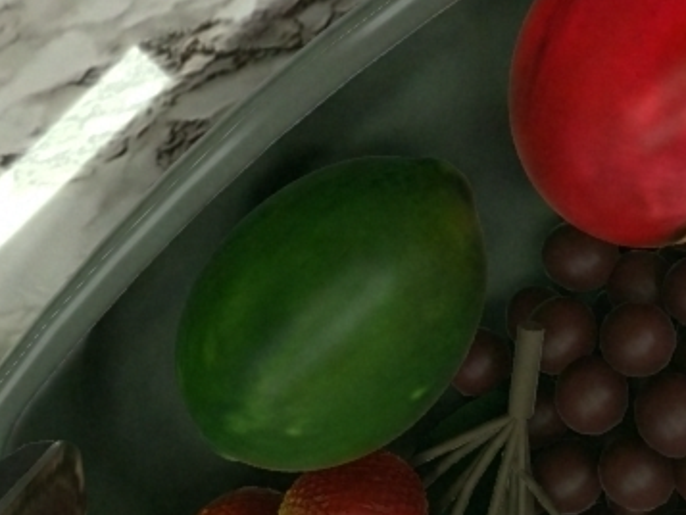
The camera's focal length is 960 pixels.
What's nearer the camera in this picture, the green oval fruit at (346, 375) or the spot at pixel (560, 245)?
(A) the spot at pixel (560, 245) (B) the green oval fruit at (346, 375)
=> B
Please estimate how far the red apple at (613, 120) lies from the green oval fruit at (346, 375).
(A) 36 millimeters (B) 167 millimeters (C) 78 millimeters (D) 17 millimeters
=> C
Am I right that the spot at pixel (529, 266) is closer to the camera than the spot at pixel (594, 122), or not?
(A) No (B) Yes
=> A
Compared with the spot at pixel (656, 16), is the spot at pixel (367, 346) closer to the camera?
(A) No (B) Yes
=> A
